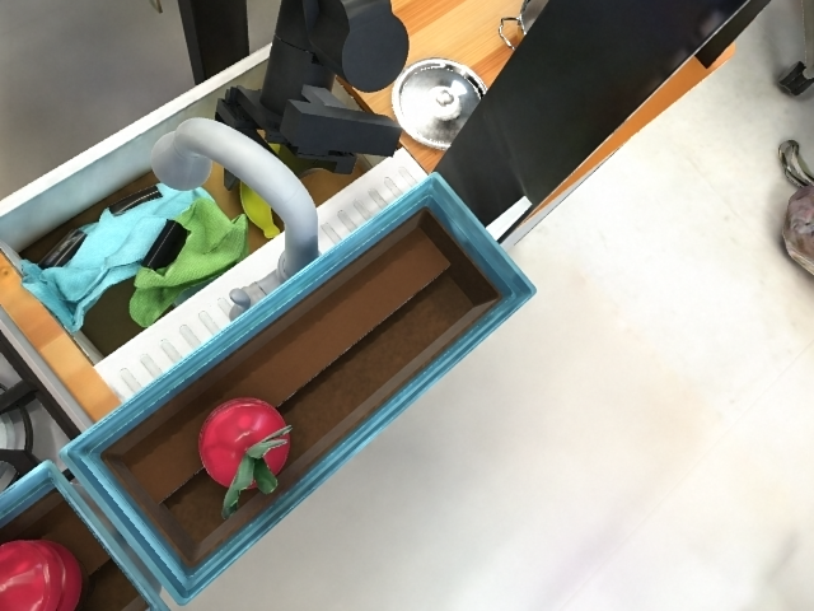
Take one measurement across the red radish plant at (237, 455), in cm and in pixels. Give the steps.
Physical span ≈ 4.8 cm
Endpoints: (204, 468), (289, 436)
Apparent span = √((289 − 204)² + (468 − 436)²) = 91 px
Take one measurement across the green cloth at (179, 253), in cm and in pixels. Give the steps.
Physical span ≈ 5.4 cm
Endpoints: (162, 229), (200, 283)
Apparent span = √((200 − 162)² + (283 − 229)²) = 66 px
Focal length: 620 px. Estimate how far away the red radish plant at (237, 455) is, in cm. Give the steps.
Distance = focal length × physical span ÷ apparent span = 620 × 4.8 ÷ 91 = 32.7 cm
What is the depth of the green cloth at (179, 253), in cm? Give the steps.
Distance = focal length × physical span ÷ apparent span = 620 × 5.4 ÷ 66 = 50.7 cm
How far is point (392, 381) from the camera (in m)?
0.41
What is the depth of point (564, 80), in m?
0.37
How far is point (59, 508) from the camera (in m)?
0.35
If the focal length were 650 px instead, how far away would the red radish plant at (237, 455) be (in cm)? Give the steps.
Distance = focal length × physical span ÷ apparent span = 650 × 4.8 ÷ 91 = 34.3 cm
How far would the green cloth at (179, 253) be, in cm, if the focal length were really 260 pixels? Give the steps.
Distance = focal length × physical span ÷ apparent span = 260 × 5.4 ÷ 66 = 21.3 cm
